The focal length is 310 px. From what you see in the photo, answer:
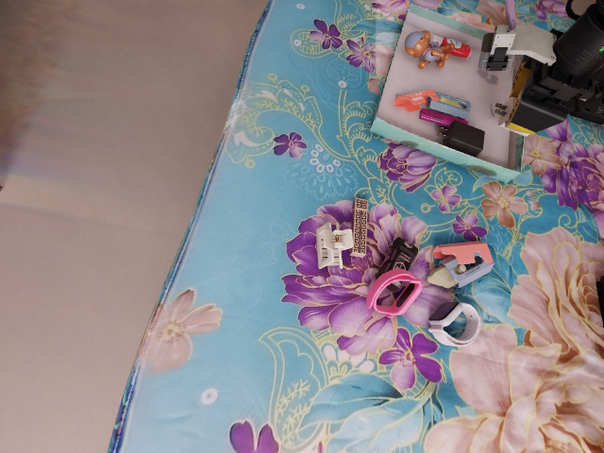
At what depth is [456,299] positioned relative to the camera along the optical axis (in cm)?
40.2

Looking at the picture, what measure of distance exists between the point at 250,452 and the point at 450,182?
0.434m

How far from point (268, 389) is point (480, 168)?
430mm

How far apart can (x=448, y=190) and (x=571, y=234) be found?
0.648 ft

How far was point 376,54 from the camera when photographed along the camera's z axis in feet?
1.839

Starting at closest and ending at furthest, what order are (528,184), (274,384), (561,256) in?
(274,384) → (561,256) → (528,184)

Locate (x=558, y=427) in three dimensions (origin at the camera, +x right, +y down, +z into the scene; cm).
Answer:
(29.4, 23.1, 35.8)

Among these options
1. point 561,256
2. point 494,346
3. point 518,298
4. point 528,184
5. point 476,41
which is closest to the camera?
point 494,346

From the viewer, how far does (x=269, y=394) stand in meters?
0.326

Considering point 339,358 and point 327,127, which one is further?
point 327,127

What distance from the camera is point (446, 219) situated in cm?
45.3

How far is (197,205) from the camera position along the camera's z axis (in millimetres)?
398

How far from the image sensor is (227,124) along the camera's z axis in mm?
449

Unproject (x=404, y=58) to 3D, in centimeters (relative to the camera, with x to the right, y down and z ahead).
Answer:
(18.4, -30.3, 56.3)

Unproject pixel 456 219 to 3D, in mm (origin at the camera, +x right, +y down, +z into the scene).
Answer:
(224, -10, 453)

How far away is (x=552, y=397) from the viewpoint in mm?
371

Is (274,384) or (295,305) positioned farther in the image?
(295,305)

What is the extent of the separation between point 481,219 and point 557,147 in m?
0.231

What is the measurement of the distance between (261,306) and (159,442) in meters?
0.156

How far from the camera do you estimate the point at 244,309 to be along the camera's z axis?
35.4 cm

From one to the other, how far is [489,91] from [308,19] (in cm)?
35.0

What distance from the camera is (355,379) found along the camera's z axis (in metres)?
0.344

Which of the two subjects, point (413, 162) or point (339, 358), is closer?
point (339, 358)
